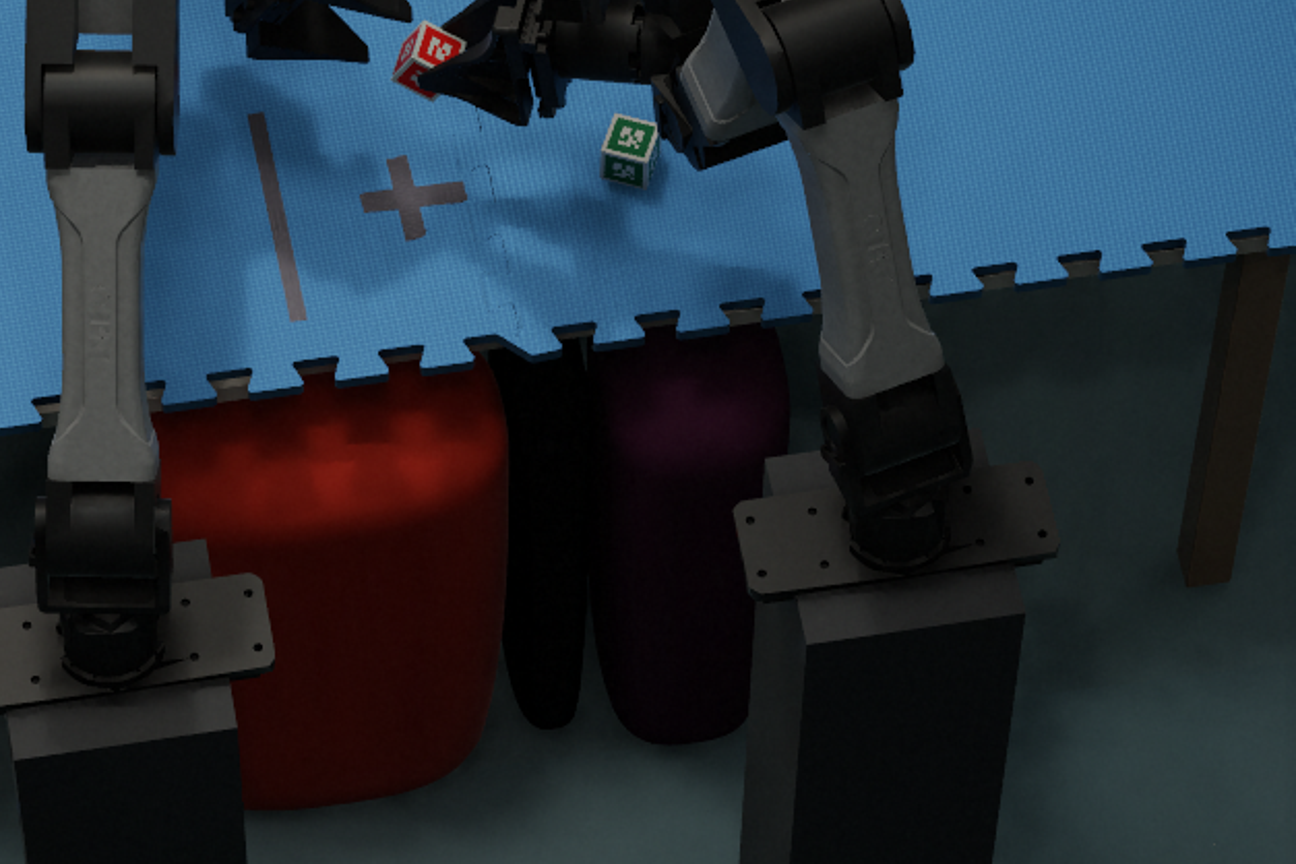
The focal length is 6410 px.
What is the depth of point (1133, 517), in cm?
475.4
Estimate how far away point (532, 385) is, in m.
4.318
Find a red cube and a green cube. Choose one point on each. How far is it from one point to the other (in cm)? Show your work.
Red cube: at (426, 46), depth ≈ 418.8 cm
Green cube: at (635, 164), depth ≈ 427.1 cm
Difference across the image ≈ 15.6 cm
Depth difference = 427.1 - 418.8 = 8.3 cm
Distance = √(difference across the image² + depth difference²) = √(15.6² + 8.3²) = 17.7 cm
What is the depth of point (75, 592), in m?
3.945
